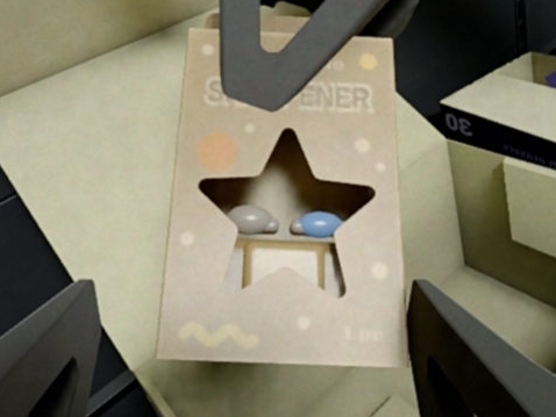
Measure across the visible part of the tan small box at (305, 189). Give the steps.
Actual size ~ 5.0 cm
Opposite edges: (172, 185), (399, 193)
Size in pixels = sqrt((399 - 172)**2 + (193 - 185)**2) = 227 px
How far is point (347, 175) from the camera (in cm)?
12.5
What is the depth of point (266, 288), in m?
0.12
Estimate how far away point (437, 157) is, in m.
0.33
